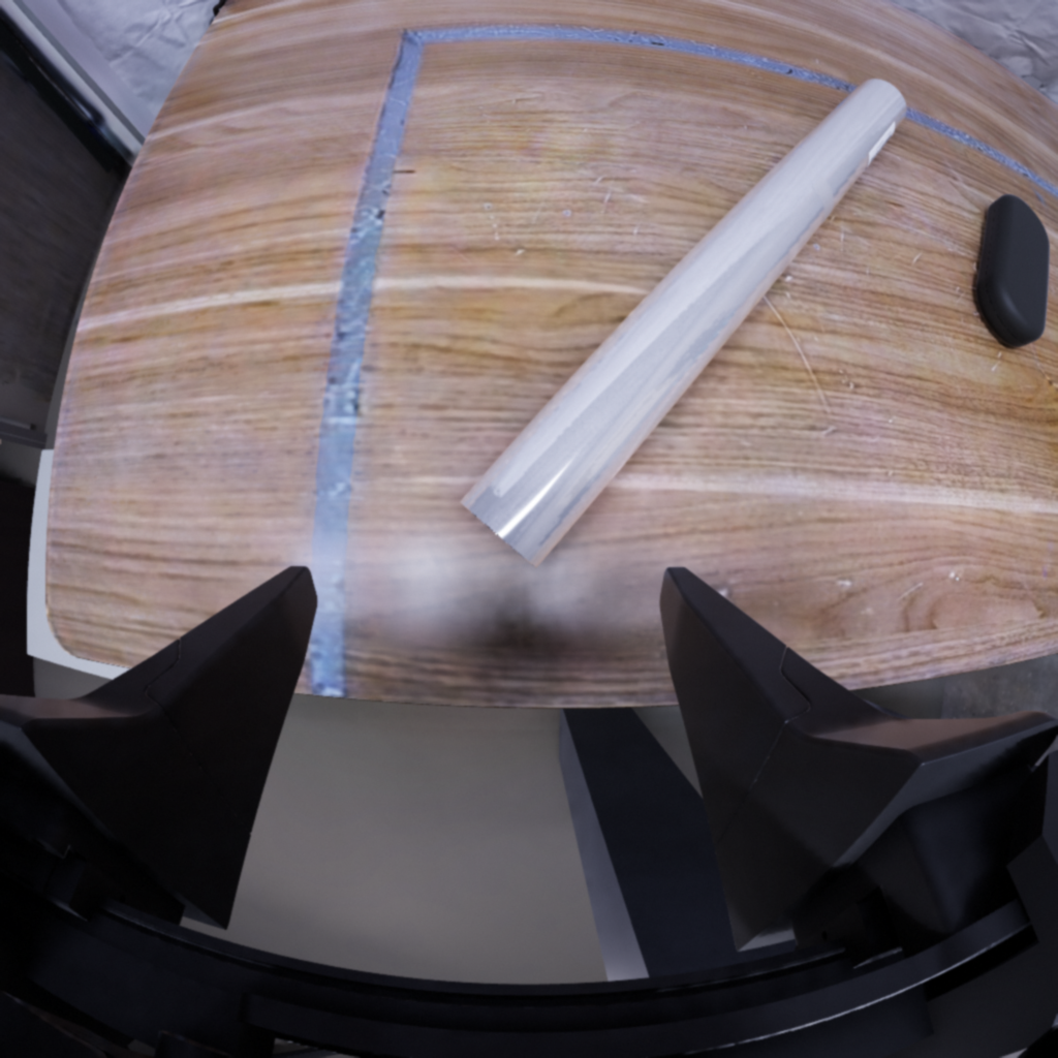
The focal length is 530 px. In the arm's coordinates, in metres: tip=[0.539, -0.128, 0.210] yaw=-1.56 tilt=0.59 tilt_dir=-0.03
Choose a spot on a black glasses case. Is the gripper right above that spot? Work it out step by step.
Black glasses case: at (1003, 299)
Where the gripper would land: (501, 571)
Gap right in the image ≈ 0.345 m
Gap up in the image ≈ 0.179 m
Image right, in the arm's axes = (cos(yaw), sin(yaw)) = (cos(-1.56), sin(-1.56)) = (0.011, -1.000)
Image up, in the arm's axes = (-sin(yaw), cos(yaw)) = (1.000, 0.011)
Move = gap right × image right + gap up × image up = 0.345 × (0.011, -1.000) + 0.179 × (1.000, 0.011) = (0.183, -0.343) m
Goal = tip + move = (0.539, -0.128) + (0.183, -0.343) = (0.722, -0.471) m
Distance to move = √(0.183² + (-0.343)²) = 0.389 m
Lined up (within 0.02 m)? 0.389 ≥ 0.02, so no
